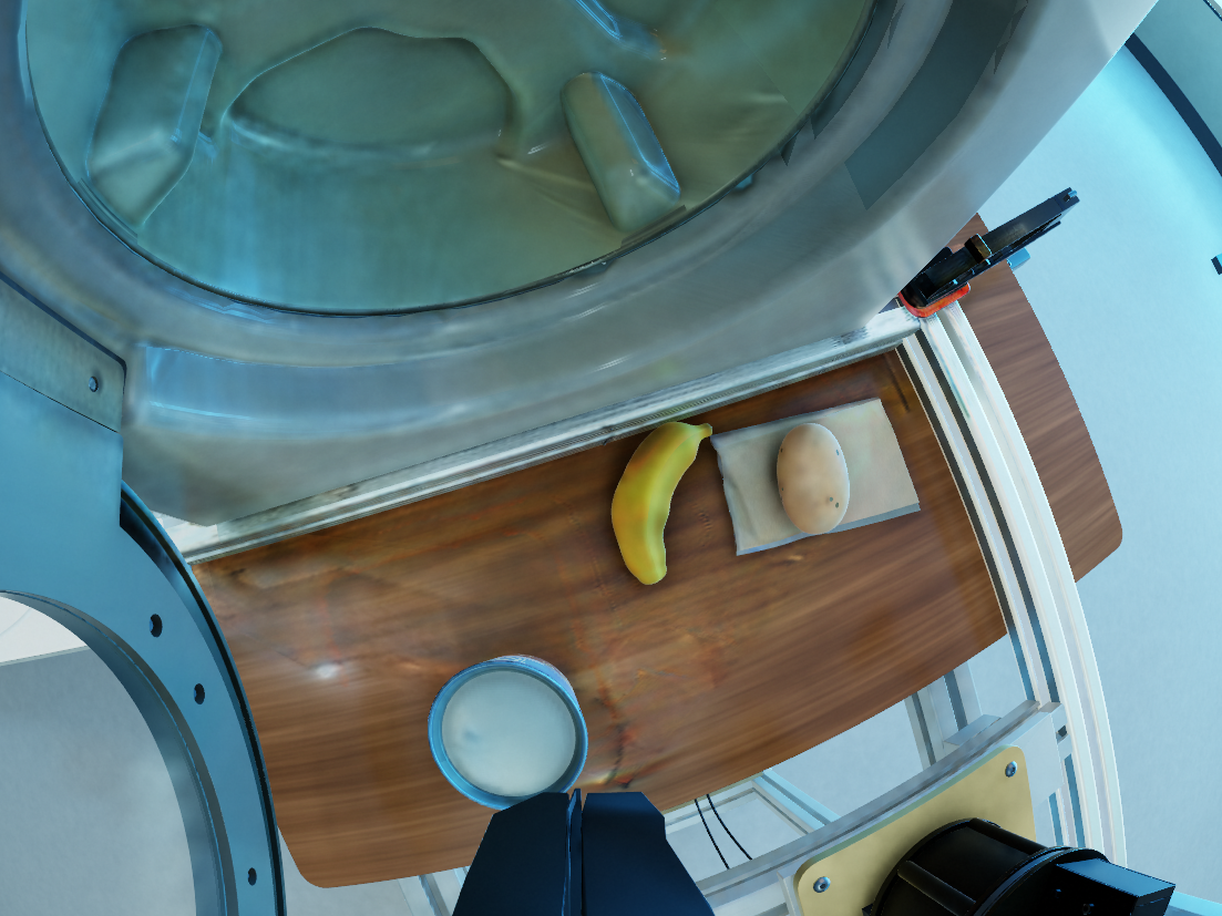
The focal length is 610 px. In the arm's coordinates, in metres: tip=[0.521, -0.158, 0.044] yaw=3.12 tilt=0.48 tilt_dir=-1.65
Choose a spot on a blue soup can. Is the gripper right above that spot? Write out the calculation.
Blue soup can: at (509, 757)
Going straight down, the gripper lands at: (561, 704)
Offset right in the picture ≈ -0.020 m
Offset up in the picture ≈ -0.022 m
Picture right, in the arm's axes = (cos(yaw), sin(yaw)) = (cos(3.12), sin(3.12)) = (-1.000, 0.022)
Picture up, in the arm's axes = (-sin(yaw), cos(yaw)) = (-0.022, -1.000)
Move = offset right × picture right + offset up × picture up = -0.020 × (-1.000, 0.022) + (-0.022) × (-0.022, -1.000) = (0.020, 0.022) m
Goal = tip + move = (0.521, -0.158) + (0.020, 0.022) = (0.541, -0.136) m
Length of the move = √(0.020² + 0.022²) = 0.030 m
Lined up (within 0.02 m)? 0.030 ≥ 0.02, so no
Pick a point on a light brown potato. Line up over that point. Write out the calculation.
Light brown potato: at (820, 458)
Going straight down, the gripper lands at: (561, 704)
Offset right in the picture ≈ 0.133 m
Offset up in the picture ≈ 0.111 m
Picture right, in the arm's axes = (cos(yaw), sin(yaw)) = (cos(3.12), sin(3.12)) = (-1.000, 0.022)
Picture up, in the arm's axes = (-sin(yaw), cos(yaw)) = (-0.022, -1.000)
Move = offset right × picture right + offset up × picture up = 0.133 × (-1.000, 0.022) + 0.111 × (-0.022, -1.000) = (-0.135, -0.108) m
Goal = tip + move = (0.521, -0.158) + (-0.135, -0.108) = (0.386, -0.266) m
Length of the move = √((-0.135)² + (-0.108)²) = 0.173 m
Lined up to begin with (within 0.02 m)? 0.173 ≥ 0.02, so no
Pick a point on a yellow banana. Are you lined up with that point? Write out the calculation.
Yellow banana: at (654, 472)
Going straight down, the gripper lands at: (561, 704)
Offset right in the picture ≈ 0.047 m
Offset up in the picture ≈ 0.106 m
Picture right, in the arm's axes = (cos(yaw), sin(yaw)) = (cos(3.12), sin(3.12)) = (-1.000, 0.022)
Picture up, in the arm's axes = (-sin(yaw), cos(yaw)) = (-0.022, -1.000)
Move = offset right × picture right + offset up × picture up = 0.047 × (-1.000, 0.022) + 0.106 × (-0.022, -1.000) = (-0.049, -0.105) m
Goal = tip + move = (0.521, -0.158) + (-0.049, -0.105) = (0.472, -0.263) m
Length of the move = √((-0.049)² + (-0.105)²) = 0.116 m
Lined up (within 0.02 m)? 0.116 ≥ 0.02, so no
